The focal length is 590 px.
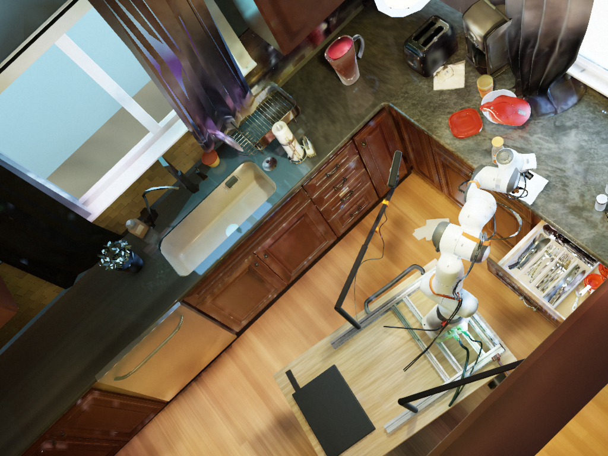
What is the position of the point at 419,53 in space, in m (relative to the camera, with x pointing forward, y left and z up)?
(2.987, -0.588, 0.887)

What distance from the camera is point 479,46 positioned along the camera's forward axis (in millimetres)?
2807

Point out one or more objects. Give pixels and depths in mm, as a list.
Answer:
- cabinet door [295, 255]: 3610 mm
- drawer [366, 198]: 3737 mm
- corner door [370, 148]: 3381 mm

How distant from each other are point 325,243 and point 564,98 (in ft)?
5.331

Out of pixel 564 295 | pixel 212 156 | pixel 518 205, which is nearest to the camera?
pixel 564 295

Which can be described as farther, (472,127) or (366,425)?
(472,127)

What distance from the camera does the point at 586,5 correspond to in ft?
7.509

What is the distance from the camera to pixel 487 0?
272.6 centimetres

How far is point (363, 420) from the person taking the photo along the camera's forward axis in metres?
2.728

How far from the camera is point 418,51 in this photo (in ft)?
9.809

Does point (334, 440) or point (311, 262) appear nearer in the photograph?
point (334, 440)

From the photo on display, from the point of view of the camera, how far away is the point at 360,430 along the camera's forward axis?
8.910ft

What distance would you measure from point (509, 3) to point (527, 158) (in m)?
0.729

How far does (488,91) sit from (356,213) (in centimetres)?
114.7

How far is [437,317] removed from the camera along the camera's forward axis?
266.6cm

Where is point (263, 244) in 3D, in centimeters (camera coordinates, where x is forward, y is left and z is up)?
(329.8, 22.9, -9.5)

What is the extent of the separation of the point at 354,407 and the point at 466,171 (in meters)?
1.319

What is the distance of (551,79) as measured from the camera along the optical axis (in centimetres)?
279.1
